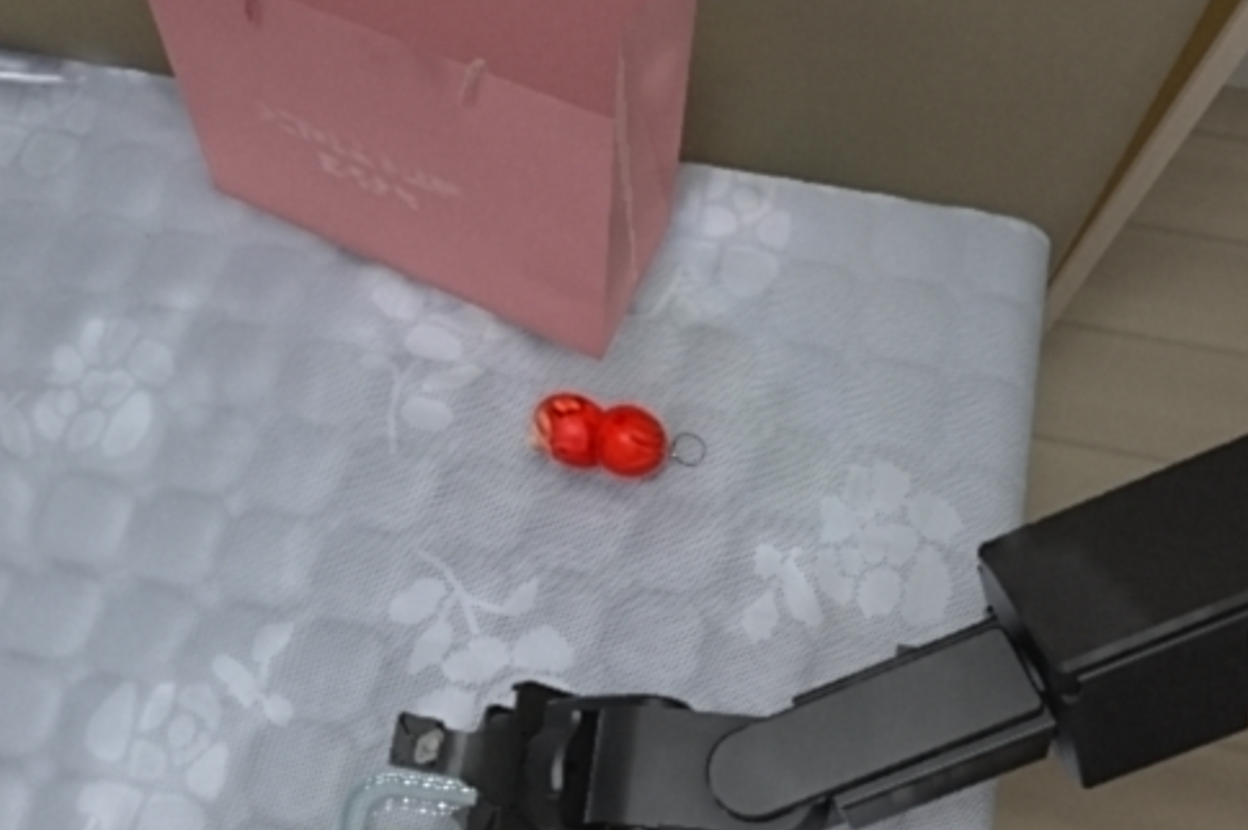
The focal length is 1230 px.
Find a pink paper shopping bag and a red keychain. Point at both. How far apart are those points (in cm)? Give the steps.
Pink paper shopping bag: pixel (292, 6), depth ≈ 73.6 cm
Red keychain: pixel (640, 447), depth ≈ 85.3 cm
Offset in the image plane ≈ 33.9 cm
Depth offset = 85.3 - 73.6 = 11.7 cm
Straight-line distance = √(offset in the image plane² + depth offset²) = √(33.9² + 11.7²) = 35.9 cm
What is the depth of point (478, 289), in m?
0.921
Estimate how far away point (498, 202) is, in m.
0.809
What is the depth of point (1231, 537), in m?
0.512
